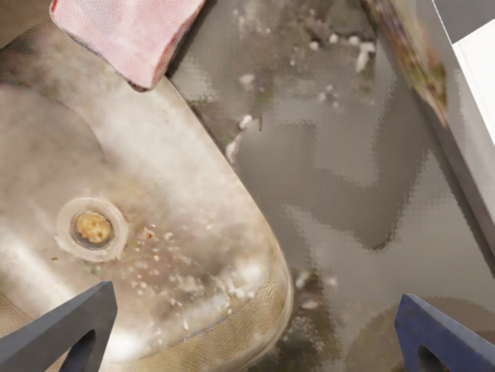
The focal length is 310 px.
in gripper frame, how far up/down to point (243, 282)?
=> 17.8 centimeters down
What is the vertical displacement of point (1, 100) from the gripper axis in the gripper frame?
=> 2.3 centimeters up
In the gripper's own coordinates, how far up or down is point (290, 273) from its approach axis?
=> 9.0 centimeters down
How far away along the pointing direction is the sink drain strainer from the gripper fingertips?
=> 23.3 centimeters
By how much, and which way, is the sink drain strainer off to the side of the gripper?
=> 18.9 centimeters to the left
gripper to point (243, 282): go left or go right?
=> left
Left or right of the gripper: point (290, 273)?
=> right
